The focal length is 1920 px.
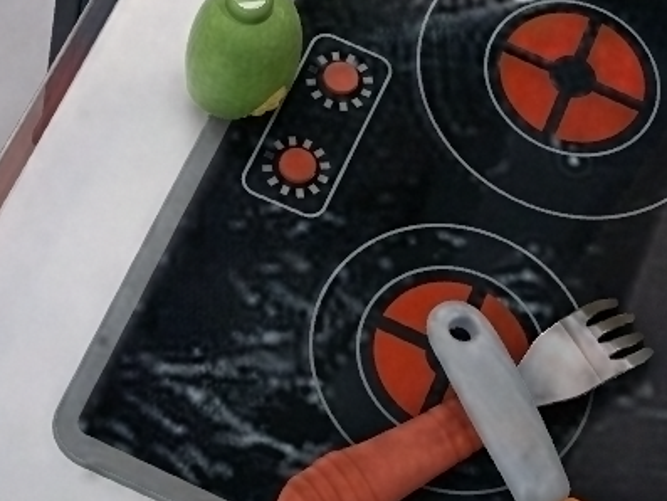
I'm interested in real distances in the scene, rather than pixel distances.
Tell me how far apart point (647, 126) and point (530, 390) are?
0.361 ft

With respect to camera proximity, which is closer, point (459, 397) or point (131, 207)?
point (459, 397)

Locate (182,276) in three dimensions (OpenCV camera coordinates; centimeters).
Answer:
(-4.6, 0.8, 59.0)

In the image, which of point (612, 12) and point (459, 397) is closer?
point (459, 397)

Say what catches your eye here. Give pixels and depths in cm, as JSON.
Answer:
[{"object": "orange pan", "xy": [493, 387], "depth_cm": 55.4}, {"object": "fork", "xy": [373, 463], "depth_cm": 55.9}]

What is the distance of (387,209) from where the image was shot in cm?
61.2

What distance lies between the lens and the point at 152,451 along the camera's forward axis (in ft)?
1.852

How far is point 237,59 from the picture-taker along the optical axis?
1.915 feet

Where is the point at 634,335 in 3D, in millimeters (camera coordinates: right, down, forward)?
(94, 26, 603)

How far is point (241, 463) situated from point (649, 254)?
15.2 centimetres

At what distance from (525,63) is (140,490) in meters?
0.198

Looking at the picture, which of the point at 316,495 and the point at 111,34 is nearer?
the point at 316,495

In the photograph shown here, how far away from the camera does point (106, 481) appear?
56.3 centimetres

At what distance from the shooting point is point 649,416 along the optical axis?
59.6 cm

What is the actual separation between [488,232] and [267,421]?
0.098 metres

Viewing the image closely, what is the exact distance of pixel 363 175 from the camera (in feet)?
2.020

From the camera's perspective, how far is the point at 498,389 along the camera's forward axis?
1.819 ft

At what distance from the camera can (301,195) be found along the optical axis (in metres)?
0.609
